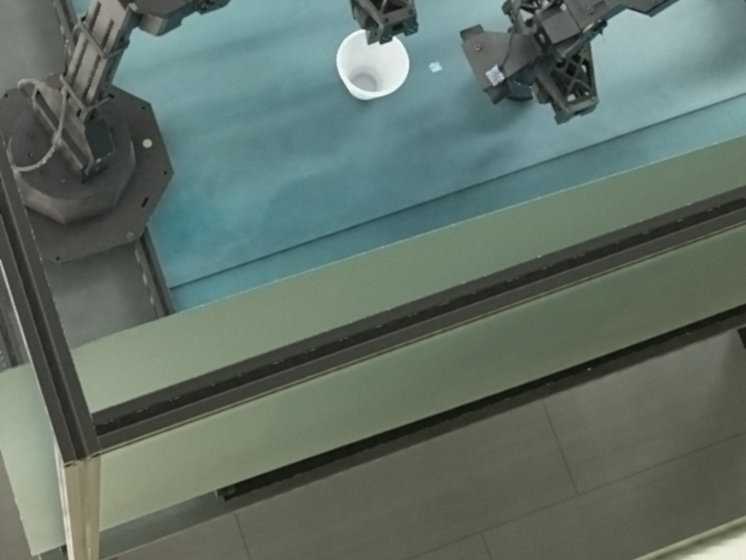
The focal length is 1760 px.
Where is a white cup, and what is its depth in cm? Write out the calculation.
Position in the image: (360, 58)
Edge pixels: (357, 31), (388, 93)
Size in pixels = sqrt((388 - 357)^2 + (93 - 31)^2) = 69 px
Actual size: about 8.1 cm
Depth = focal length * actual size / size in pixels = 1760 * 8.1 / 69 = 206.6 cm
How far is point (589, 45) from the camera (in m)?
1.938
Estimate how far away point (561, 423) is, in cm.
273.0
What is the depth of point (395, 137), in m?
2.054
